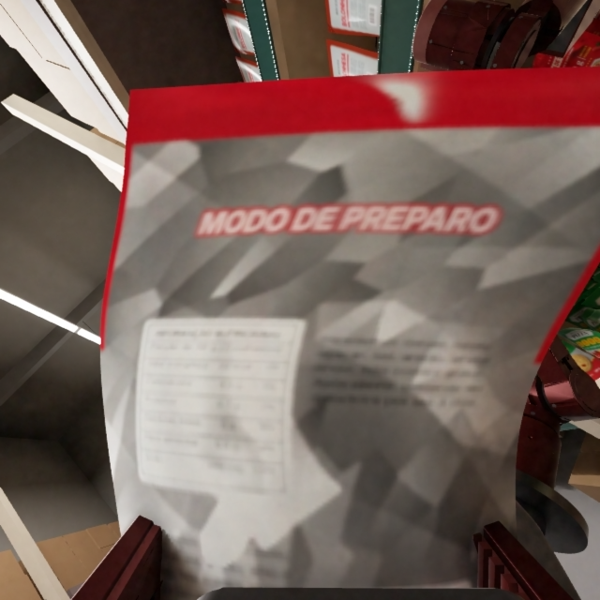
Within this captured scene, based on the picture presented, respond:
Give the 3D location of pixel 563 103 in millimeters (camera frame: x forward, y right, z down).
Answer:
(73, 61, -46)

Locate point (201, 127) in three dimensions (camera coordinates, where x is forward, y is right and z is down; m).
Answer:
(0.079, -0.025, -0.043)

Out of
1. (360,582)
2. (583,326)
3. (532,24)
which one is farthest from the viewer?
(583,326)

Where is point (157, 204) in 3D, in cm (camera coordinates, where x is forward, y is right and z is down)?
(8.0, -3.6, -2.4)

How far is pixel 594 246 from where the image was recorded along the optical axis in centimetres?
7.4

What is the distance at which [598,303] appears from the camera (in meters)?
0.836

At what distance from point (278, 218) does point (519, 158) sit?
5.9 cm

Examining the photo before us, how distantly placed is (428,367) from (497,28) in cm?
36.5

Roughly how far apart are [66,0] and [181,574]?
4.698 ft

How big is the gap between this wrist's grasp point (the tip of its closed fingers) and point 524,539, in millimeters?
423

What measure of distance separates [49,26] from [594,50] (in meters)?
1.472

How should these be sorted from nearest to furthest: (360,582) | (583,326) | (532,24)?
(360,582) → (532,24) → (583,326)

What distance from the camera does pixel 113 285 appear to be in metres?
0.083

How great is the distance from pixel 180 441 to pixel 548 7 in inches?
17.50

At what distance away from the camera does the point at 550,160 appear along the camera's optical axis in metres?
0.073

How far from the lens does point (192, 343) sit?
0.077 m

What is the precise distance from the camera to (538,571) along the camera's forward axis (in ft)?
0.204

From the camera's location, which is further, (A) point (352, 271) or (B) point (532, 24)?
(B) point (532, 24)

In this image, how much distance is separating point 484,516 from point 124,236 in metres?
0.113

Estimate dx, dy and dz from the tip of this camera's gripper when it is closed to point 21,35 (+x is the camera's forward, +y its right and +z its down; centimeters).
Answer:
(116.2, -112.2, -112.6)

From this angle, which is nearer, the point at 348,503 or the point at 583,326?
the point at 348,503

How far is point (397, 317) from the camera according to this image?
7.4cm

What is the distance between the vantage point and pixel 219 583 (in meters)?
0.070

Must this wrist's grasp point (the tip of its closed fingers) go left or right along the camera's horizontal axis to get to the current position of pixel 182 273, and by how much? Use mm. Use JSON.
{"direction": "left", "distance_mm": 34}

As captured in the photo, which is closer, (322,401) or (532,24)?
(322,401)

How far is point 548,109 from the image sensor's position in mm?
73

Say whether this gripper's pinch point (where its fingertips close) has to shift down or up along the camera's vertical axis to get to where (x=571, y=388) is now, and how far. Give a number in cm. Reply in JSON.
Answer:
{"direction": "down", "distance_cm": 8.0}
